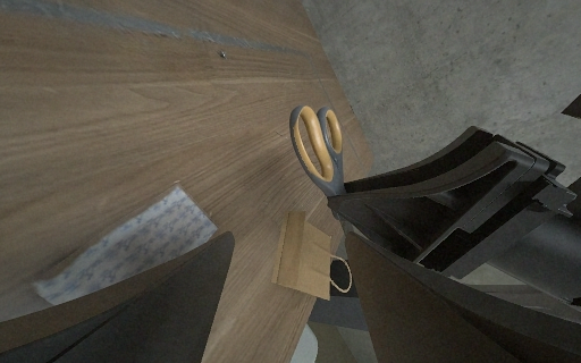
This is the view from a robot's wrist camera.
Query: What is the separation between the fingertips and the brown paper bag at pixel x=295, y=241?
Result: 200 millimetres
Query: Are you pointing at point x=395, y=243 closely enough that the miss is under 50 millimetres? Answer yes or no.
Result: no
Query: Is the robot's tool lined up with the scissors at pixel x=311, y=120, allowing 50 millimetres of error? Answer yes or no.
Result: yes
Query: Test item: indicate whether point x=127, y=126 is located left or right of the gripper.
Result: left
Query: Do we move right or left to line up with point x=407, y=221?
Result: right
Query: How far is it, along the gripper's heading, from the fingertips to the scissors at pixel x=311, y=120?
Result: 96 millimetres
